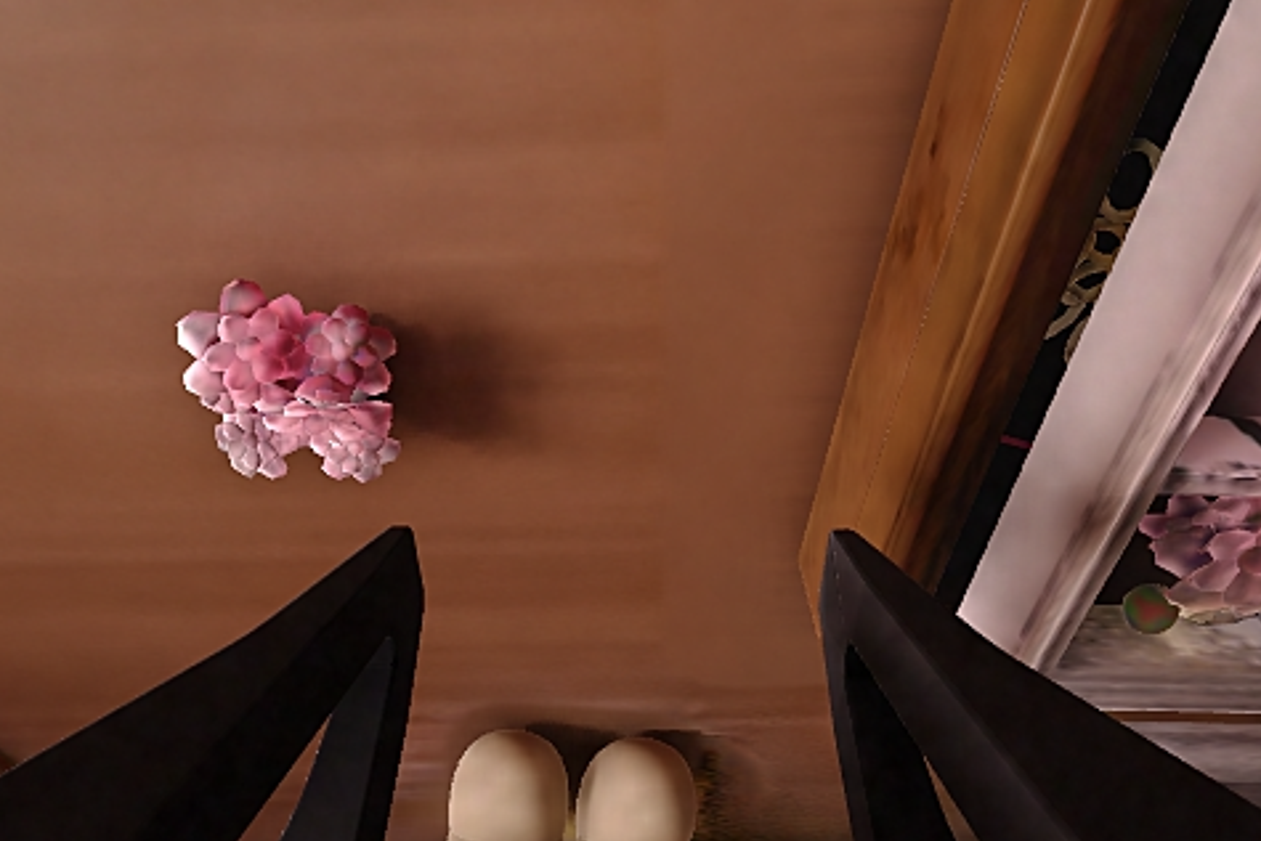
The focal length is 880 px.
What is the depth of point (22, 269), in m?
0.19
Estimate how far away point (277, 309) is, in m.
0.17
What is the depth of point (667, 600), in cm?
25.4
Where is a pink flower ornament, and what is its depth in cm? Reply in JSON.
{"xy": [266, 367], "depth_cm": 17.4}
